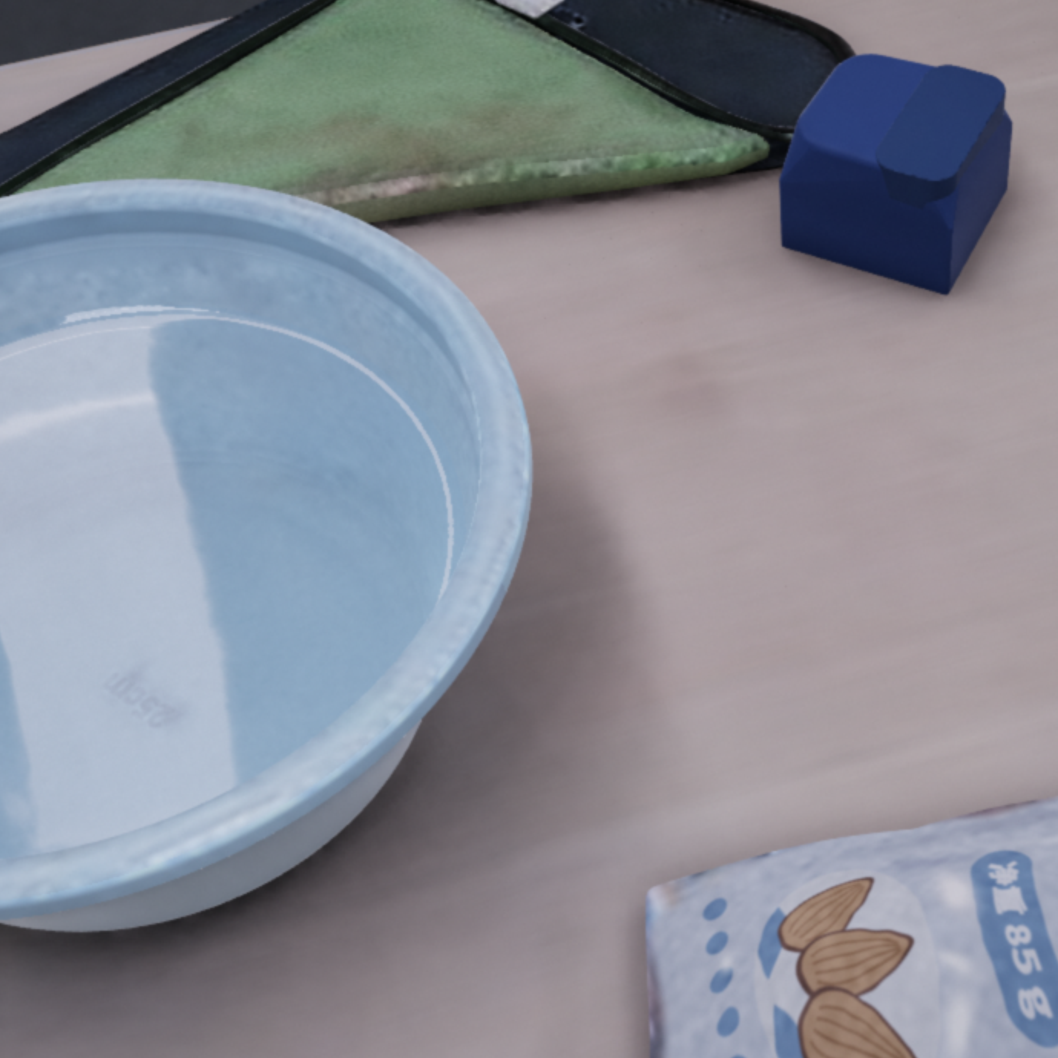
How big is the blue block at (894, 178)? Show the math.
Physical span ≈ 7.6 cm
Edge pixels: (867, 271), (928, 64)
Apparent span = √((928 - 867)² + (271 - 64)²) = 216 px
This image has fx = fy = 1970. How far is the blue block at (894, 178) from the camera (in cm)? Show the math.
Distance from the camera = focal length · physical span / apparent span = 1970 · 7.6 / 216 = 69.3 cm
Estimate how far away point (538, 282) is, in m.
0.72
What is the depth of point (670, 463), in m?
0.66
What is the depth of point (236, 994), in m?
0.55
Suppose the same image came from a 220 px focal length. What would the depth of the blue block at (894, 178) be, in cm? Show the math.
Distance from the camera = focal length · physical span / apparent span = 220 · 7.6 / 216 = 7.7 cm
